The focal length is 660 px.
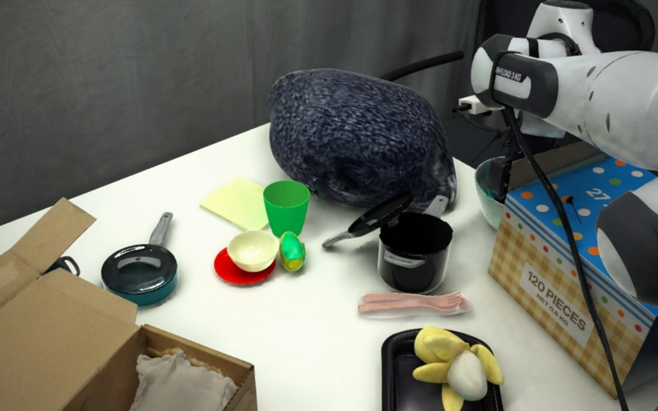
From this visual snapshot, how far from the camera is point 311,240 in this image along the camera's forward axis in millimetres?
1132

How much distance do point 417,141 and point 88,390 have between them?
2.191 ft

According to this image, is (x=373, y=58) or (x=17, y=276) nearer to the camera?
(x=17, y=276)

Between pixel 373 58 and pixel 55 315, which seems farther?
pixel 373 58

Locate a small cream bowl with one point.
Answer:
[250,257]

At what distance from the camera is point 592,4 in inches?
71.22

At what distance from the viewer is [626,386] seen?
2.899 feet

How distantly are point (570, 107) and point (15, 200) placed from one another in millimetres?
1155

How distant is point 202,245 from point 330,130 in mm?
289

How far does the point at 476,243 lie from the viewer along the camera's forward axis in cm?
114.6

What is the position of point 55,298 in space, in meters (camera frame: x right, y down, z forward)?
(-0.343, 0.117, 0.834)

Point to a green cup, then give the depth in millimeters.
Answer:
[285, 214], 1082 millimeters

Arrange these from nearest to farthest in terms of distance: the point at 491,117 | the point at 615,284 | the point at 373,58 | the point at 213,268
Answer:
the point at 615,284 < the point at 213,268 < the point at 373,58 < the point at 491,117

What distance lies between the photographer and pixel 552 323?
0.969 metres

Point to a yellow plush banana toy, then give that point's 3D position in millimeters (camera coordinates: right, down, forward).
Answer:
(466, 372), at (175, 212, 842)

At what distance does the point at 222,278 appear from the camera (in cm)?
105.0

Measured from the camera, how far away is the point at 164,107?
1.542 metres

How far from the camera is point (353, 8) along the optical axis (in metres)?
1.825

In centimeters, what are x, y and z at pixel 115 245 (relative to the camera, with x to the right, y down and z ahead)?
(-35.3, 6.7, 110.0)

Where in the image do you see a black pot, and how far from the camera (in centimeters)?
[428,236], 108.8 centimeters

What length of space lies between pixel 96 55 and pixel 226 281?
2.030 feet
